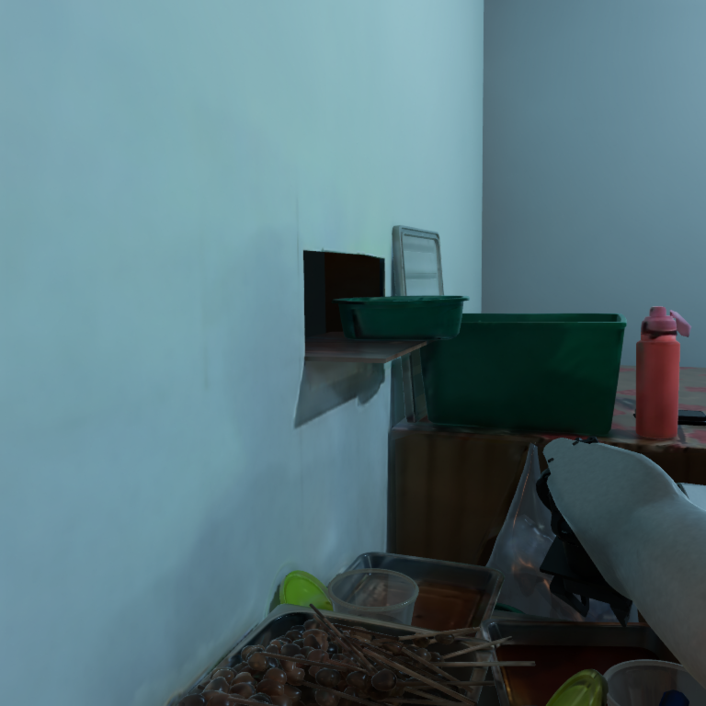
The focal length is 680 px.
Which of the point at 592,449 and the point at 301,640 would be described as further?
the point at 301,640

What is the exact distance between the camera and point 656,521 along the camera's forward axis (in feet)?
1.69

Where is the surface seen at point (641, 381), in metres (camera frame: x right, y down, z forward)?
(0.628, 0.063, 1.481)

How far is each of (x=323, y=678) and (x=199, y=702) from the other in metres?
0.14

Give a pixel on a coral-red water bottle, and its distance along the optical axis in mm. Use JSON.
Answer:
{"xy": [657, 399], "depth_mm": 1458}

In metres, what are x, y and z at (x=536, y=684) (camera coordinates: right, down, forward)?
(0.251, 0.454, 0.932)

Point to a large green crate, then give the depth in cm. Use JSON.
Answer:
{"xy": [495, 362], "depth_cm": 155.3}

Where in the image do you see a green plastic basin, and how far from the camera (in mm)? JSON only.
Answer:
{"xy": [416, 322], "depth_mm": 1338}

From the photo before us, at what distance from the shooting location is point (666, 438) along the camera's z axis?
146.6 cm

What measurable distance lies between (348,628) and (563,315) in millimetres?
1167

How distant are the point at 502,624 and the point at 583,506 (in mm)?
533

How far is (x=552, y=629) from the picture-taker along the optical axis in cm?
103.4

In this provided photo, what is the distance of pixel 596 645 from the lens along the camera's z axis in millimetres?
1025

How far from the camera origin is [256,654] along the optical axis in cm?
76.6

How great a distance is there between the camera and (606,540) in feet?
1.80

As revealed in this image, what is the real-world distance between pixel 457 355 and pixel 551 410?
0.799ft

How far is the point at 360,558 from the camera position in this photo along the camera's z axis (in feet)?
4.22

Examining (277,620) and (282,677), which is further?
(277,620)

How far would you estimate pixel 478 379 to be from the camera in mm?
1573

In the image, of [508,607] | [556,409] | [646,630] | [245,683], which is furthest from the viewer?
[556,409]
